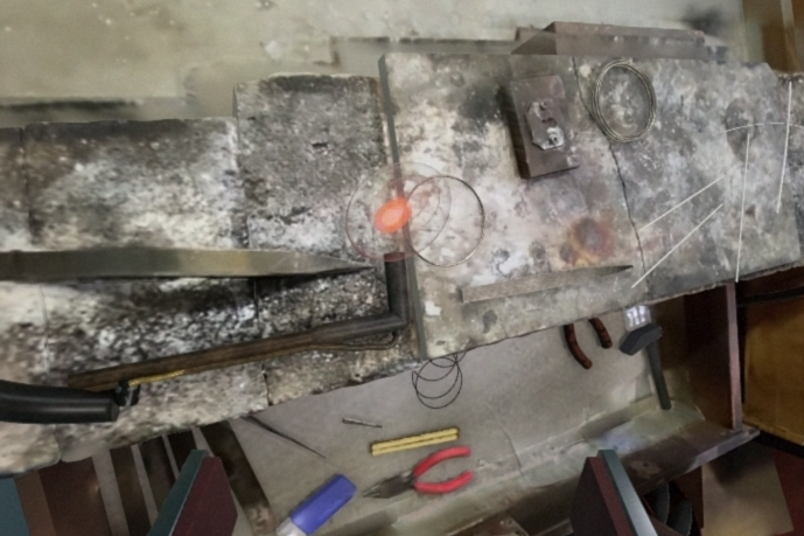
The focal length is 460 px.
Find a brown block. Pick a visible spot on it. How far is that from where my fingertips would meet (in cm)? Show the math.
Where the fingertips would meet: at (403, 486), depth ≈ 10.8 cm
Brown block: at (535, 152), depth ≈ 32.5 cm
Forward = object depth - fingertip depth = 32.5 - 10.8 = 21.7 cm
Right of the fingertips ≈ 9.3 cm
Down from the fingertips ≈ -12.5 cm
Straight-line distance = √(forward² + right² + down²) = √(21.7² + 9.3² + (-12.5)²) = 26.7 cm
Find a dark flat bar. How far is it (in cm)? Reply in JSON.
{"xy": [126, 489], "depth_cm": 41.8}
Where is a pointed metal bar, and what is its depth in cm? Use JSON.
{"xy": [211, 262], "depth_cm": 25.6}
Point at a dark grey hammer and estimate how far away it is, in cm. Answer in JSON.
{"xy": [641, 341], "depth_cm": 62.7}
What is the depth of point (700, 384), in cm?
62.2
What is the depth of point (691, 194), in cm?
39.8
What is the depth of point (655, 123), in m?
0.384
